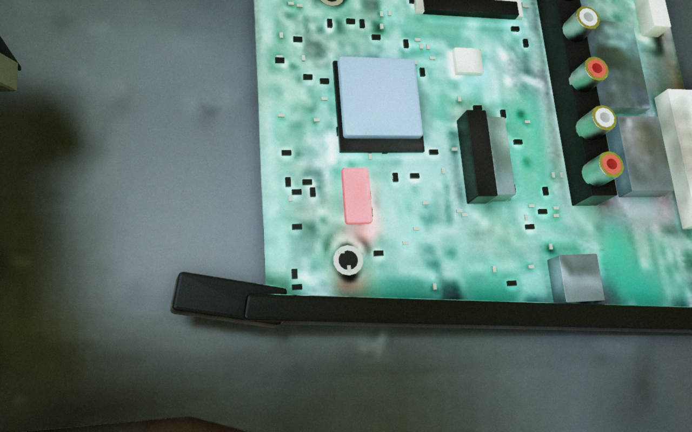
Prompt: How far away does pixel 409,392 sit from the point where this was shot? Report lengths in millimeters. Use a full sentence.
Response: The camera sees pixel 409,392 at a depth of 202 mm.

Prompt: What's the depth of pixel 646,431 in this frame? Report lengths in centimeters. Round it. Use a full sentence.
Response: Pixel 646,431 appears at a camera distance of 21 cm.

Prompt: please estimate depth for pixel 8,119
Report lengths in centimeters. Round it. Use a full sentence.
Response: Pixel 8,119 is at a depth of 20 cm.

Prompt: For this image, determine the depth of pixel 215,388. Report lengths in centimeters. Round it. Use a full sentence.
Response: Along the camera's viewing axis, pixel 215,388 is 20 cm out.

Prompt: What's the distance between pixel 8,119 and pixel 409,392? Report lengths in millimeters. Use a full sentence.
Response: The estimated distance from pixel 409,392 to pixel 8,119 is 148 mm.

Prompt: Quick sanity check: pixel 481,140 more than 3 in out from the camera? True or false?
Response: True.

